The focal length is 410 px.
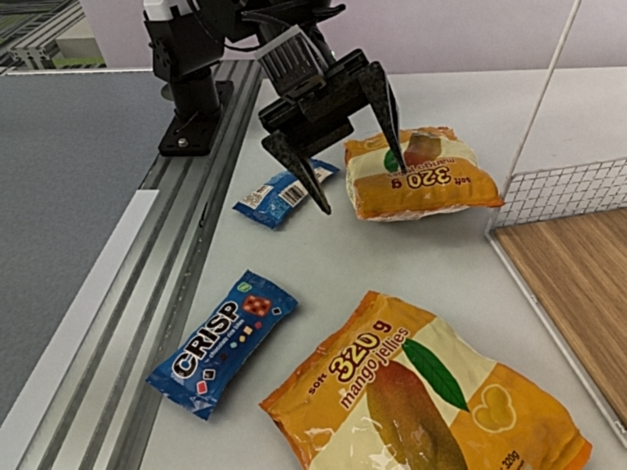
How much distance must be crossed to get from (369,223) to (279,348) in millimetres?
178

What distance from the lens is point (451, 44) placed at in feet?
2.346

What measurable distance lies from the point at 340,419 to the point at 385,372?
0.138 ft

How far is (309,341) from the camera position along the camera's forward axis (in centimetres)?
35.9

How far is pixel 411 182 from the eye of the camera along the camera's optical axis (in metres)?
0.400

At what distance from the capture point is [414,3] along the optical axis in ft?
2.213

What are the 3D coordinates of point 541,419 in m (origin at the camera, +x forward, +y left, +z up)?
(0.246, -0.138, -0.112)

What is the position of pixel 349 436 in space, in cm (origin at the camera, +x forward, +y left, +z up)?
(25.1, -2.2, -12.4)

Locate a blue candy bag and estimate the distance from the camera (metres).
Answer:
(206, 360), 0.326 metres

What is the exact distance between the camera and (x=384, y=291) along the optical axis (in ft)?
1.288

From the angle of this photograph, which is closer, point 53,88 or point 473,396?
point 473,396

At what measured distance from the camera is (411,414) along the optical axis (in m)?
0.247

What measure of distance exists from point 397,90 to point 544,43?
27.2 cm

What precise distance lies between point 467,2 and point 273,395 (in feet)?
2.235

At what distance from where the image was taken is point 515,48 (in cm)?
71.0

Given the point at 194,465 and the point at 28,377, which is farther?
the point at 28,377

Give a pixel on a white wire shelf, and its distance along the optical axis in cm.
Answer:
(511, 268), 39.7 cm

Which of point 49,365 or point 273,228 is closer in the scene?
point 49,365

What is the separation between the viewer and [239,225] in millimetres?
469
